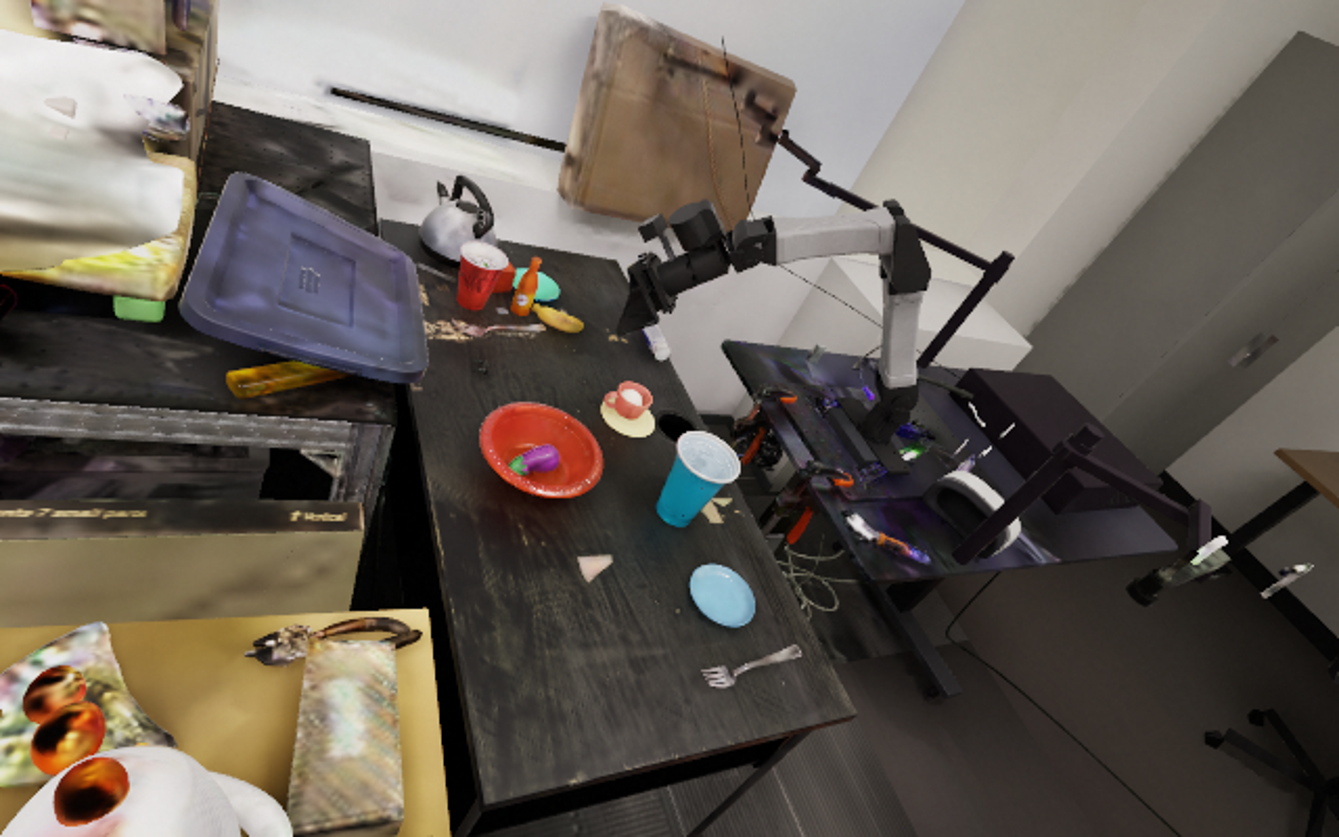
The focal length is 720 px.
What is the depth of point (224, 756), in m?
0.61
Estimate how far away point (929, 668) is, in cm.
203.0
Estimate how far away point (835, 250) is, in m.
1.12
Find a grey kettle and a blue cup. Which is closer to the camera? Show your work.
Grey kettle: at (446, 227), depth ≈ 127.4 cm
Blue cup: at (695, 453), depth ≈ 106.0 cm
Compare the depths: 106.0 < 127.4
Closer to the camera: blue cup
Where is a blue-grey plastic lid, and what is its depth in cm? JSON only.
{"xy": [356, 285], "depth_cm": 98.4}
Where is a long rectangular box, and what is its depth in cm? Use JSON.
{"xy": [348, 720], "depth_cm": 62.3}
